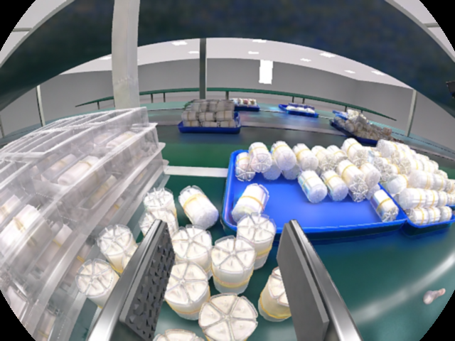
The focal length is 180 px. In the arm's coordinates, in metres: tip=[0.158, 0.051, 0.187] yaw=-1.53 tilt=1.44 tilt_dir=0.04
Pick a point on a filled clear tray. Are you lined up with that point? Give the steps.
Filled clear tray: at (91, 202)
Going straight down, the gripper lands at: (223, 310)
Offset right in the image ≈ -0.134 m
Offset up in the image ≈ 0.053 m
Image right, in the arm's axes = (cos(yaw), sin(yaw)) = (cos(-1.53), sin(-1.53)) = (0.041, -0.999)
Image up, in the arm's axes = (-sin(yaw), cos(yaw)) = (0.999, 0.041)
Move = offset right × image right + offset up × image up = -0.134 × (0.041, -0.999) + 0.053 × (0.999, 0.041) = (0.047, 0.136) m
New position = tip + move = (0.158, 0.051) + (0.047, 0.136) = (0.205, 0.187) m
Distance to move = √(0.047² + 0.136²) = 0.144 m
Lined up (within 0.02 m)? 0.144 ≥ 0.02, so no
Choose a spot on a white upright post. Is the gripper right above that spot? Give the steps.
White upright post: at (125, 35)
Going straight down, the gripper lands at: (223, 310)
Offset right in the image ≈ -0.195 m
Offset up in the image ≈ 0.265 m
Image right, in the arm's axes = (cos(yaw), sin(yaw)) = (cos(-1.53), sin(-1.53)) = (0.041, -0.999)
Image up, in the arm's axes = (-sin(yaw), cos(yaw)) = (0.999, 0.041)
Move = offset right × image right + offset up × image up = -0.195 × (0.041, -0.999) + 0.265 × (0.999, 0.041) = (0.257, 0.206) m
New position = tip + move = (0.158, 0.051) + (0.257, 0.206) = (0.415, 0.257) m
Distance to move = √(0.257² + 0.206²) = 0.329 m
Lined up (within 0.02 m)? 0.329 ≥ 0.02, so no
